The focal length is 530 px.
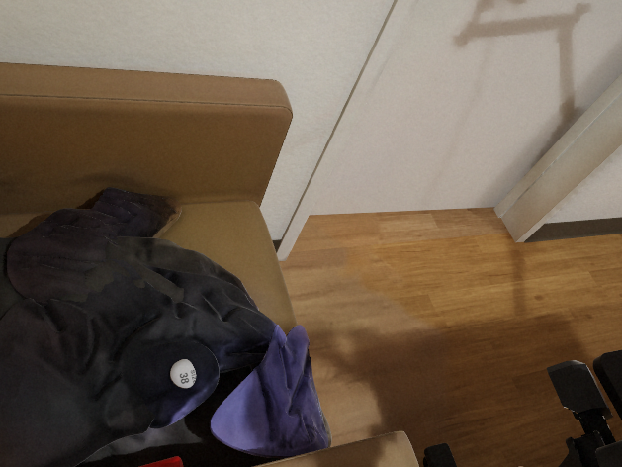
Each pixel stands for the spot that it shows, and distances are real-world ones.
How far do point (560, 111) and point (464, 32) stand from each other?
1.862ft

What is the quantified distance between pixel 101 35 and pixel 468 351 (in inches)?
52.56

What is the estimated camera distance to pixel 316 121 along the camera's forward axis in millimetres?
1158

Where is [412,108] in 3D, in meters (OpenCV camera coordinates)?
(0.276, -0.339, 1.445)

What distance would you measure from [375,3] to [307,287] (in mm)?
880

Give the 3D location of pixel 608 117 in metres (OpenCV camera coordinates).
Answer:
(0.908, -0.355, 1.628)

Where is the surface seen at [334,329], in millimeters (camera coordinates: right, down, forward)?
(69, 280, 1548)

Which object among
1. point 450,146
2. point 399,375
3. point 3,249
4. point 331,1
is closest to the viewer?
point 3,249

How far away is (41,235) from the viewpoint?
2.727 feet

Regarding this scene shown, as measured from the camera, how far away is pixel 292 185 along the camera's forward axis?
1.33 meters

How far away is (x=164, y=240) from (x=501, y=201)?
4.864 ft

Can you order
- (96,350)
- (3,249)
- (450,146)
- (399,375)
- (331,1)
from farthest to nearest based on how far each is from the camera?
1. (450,146)
2. (399,375)
3. (331,1)
4. (3,249)
5. (96,350)

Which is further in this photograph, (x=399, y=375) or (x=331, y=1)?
(x=399, y=375)

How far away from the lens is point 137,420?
2.290 feet

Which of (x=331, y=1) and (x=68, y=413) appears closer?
(x=68, y=413)

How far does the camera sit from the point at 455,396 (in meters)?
1.55

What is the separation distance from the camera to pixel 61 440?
66.0 centimetres

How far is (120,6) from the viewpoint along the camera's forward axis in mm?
818

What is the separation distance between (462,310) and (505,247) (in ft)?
1.25

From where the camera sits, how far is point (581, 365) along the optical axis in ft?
1.34

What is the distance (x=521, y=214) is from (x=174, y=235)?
1390 millimetres

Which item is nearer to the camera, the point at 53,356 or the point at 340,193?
the point at 53,356

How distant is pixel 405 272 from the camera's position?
1.76 metres
